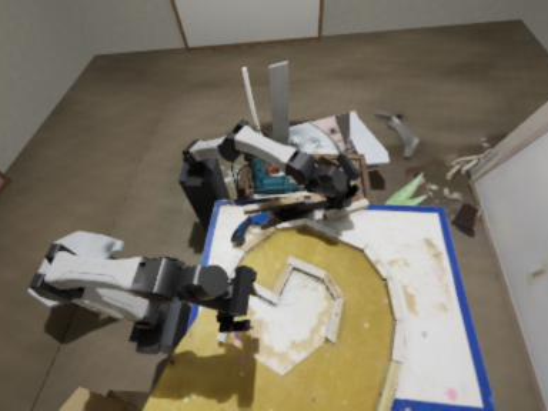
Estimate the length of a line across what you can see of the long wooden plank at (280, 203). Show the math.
Actual span ≈ 22.7 cm
Opposite edges: (244, 210), (304, 199)
Apparent span = √((304 - 244)² + (210 - 199)²) = 61 px
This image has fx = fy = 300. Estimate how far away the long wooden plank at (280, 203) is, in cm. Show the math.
Depth = focal length · actual span / apparent span = 300 · 22.7 / 61 = 111.6 cm
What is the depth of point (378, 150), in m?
1.654
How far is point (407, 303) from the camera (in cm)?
90.8
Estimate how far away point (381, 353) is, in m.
0.830
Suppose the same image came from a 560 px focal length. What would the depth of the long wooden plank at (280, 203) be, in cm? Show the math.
Depth = focal length · actual span / apparent span = 560 · 22.7 / 61 = 208.4 cm
